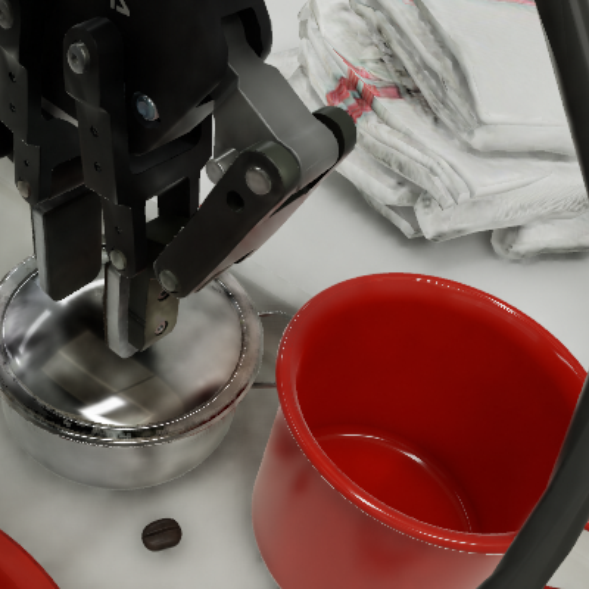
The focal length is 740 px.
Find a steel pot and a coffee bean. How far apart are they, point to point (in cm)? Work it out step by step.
Steel pot: pixel (134, 471), depth ≈ 24.5 cm
Coffee bean: pixel (161, 530), depth ≈ 24.3 cm
Difference in the image plane ≈ 2.1 cm
Depth difference = 24.5 - 24.3 = 0.2 cm
Distance = sqrt(difference in the image plane^2 + depth difference^2) = sqrt(2.1^2 + 0.2^2) = 2.1 cm
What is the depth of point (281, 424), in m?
0.211
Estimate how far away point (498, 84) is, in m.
0.338
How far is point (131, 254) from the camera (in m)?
0.194
